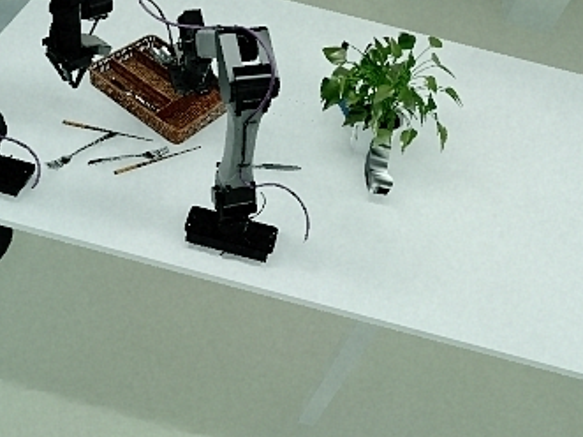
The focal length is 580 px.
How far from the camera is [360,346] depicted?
1388 mm

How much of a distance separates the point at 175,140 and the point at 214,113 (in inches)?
5.23

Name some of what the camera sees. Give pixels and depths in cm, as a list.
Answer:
- potted plant (381, 124): 146.8 cm

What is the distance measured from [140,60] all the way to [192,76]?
0.387 m

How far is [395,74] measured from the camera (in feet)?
4.377

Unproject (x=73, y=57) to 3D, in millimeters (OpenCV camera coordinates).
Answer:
(-459, -339, 1175)

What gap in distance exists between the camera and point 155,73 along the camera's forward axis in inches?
61.52

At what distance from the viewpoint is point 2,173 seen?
1.215 m

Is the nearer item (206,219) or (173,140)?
(206,219)

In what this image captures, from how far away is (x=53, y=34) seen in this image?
1147 millimetres

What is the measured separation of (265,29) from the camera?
98.0 centimetres

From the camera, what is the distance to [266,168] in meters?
1.429

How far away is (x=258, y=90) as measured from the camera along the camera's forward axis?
38.16 inches

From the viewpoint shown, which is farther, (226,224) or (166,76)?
(166,76)

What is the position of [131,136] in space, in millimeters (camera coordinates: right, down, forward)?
(-398, -204, 1404)

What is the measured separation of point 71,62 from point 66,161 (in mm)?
252

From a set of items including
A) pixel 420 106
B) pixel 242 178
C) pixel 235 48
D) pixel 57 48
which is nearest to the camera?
pixel 235 48

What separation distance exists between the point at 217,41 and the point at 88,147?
54.4 centimetres
